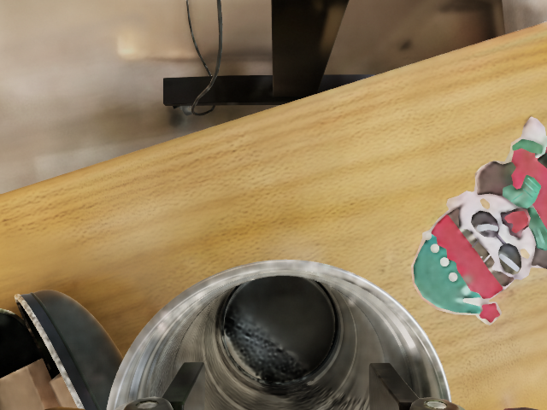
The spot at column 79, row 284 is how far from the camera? Estimated at 27.6 cm.
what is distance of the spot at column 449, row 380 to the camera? Close to 27.3 cm.
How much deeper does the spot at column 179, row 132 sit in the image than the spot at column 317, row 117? I'd say 93.6 cm.
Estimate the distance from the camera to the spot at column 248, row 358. The depth is 24.4 cm.
